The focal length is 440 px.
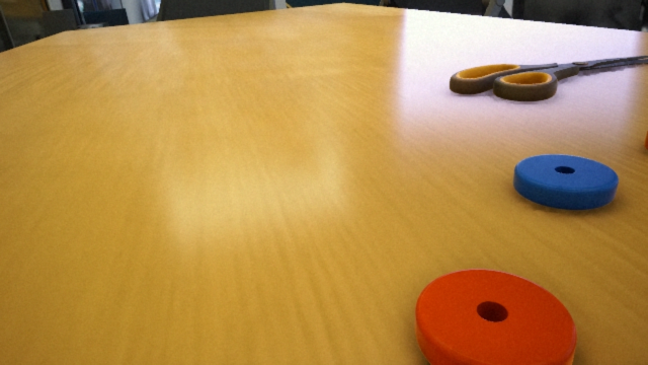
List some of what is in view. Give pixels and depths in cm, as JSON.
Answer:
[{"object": "blue disc", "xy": [532, 180], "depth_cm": 17.6}, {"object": "scissors", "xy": [505, 84], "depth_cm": 30.9}]

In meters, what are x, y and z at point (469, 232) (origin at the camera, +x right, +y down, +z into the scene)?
(0.053, 0.018, 0.162)

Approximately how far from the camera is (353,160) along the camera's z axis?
23.3cm

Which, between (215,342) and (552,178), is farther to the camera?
(552,178)

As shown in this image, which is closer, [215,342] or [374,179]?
[215,342]

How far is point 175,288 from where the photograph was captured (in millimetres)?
146

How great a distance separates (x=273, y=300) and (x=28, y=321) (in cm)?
7.6

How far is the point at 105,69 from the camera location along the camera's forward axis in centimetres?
59.1

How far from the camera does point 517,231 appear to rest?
6.31 inches

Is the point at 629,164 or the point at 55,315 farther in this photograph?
the point at 629,164

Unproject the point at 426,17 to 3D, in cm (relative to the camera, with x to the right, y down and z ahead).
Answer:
(20.4, -32.6, 87.7)

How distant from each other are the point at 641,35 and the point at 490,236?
494mm

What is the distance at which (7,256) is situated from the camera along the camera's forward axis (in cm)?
17.3

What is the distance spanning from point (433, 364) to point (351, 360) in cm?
2.0

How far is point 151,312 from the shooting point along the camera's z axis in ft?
0.445

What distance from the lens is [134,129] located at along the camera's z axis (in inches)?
12.60

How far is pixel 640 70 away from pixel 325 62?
0.982 ft

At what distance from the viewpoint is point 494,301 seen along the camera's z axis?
11.5 centimetres
